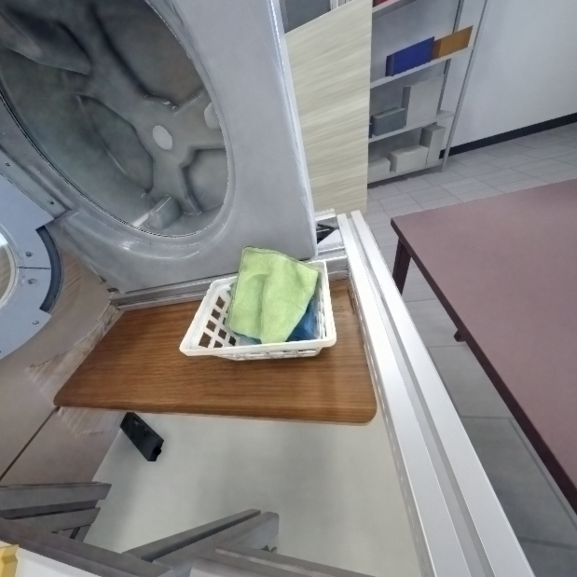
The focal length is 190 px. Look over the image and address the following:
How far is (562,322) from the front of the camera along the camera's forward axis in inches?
11.04

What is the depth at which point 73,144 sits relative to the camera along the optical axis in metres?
0.245

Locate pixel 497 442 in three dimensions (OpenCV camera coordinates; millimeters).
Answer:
(767, 574, 698)

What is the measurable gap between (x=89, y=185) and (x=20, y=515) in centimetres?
41.3

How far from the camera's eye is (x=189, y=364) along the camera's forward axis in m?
0.239

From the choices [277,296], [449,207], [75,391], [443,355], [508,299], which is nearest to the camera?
[277,296]

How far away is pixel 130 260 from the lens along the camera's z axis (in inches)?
11.12

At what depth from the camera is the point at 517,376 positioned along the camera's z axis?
0.251 metres

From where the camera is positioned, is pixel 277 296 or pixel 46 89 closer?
pixel 277 296

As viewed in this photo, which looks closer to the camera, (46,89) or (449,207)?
(46,89)

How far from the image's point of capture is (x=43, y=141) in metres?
0.217

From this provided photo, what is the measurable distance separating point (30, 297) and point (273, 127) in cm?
33.9

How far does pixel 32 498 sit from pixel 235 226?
0.400m

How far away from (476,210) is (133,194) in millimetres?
776

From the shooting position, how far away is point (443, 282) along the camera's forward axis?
0.376 m

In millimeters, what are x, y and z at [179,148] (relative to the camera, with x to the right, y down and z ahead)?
(-160, -200, 267)

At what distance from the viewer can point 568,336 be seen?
26.8 cm

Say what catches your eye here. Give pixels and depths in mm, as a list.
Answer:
- black rectangular block (151, 452): 280 mm
- washing machine (269, 213): 220 mm
- green cloth (279, 288): 193 mm
- white basket (222, 285): 239 mm
